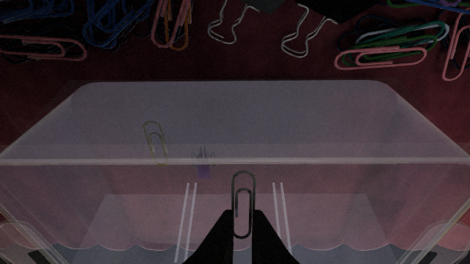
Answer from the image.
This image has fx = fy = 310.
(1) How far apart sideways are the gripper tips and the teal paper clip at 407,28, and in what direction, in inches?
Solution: right by 2.0
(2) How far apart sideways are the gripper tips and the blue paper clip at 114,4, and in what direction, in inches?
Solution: left by 1.5
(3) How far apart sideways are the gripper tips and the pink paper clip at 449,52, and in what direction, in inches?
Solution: right by 2.8
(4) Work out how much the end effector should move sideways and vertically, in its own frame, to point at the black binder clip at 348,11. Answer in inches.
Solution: right by 1.2, up by 2.8
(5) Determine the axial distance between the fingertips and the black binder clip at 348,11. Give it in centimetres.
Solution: 1.8
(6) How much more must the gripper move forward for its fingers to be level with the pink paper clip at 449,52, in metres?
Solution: 0.025
